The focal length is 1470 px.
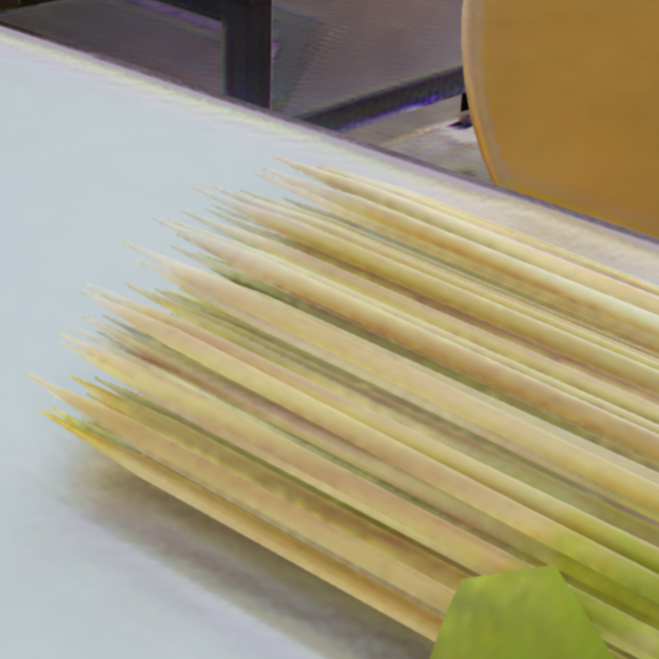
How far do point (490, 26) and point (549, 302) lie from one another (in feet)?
0.925

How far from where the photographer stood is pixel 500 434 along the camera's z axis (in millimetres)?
181

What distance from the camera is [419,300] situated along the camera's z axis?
20.8cm

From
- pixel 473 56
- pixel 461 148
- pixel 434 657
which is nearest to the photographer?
pixel 434 657

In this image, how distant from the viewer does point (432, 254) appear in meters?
0.232

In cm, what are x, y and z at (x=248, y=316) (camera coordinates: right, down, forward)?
(-1.1, -0.2, 20.7)

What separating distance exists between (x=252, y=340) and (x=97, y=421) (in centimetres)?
2.5

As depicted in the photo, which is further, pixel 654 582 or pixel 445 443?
pixel 445 443

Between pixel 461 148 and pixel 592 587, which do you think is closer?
pixel 592 587

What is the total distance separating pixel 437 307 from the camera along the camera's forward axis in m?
0.206

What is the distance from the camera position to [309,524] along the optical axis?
0.599ft

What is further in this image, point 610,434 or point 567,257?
point 567,257

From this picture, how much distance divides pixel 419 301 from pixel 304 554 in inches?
1.66

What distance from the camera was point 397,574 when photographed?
0.175m

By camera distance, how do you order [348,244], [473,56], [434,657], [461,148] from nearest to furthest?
[434,657] → [348,244] → [473,56] → [461,148]

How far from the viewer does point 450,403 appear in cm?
18.3

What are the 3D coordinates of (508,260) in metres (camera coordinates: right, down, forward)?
(0.026, -0.010, 0.213)

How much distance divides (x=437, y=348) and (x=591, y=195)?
321mm

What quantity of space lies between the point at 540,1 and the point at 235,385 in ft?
1.013

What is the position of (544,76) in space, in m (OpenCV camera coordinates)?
(0.070, -0.083, 0.483)

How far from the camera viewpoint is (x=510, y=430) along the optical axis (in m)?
0.178

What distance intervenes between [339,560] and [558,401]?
0.111ft

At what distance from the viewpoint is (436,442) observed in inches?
7.09
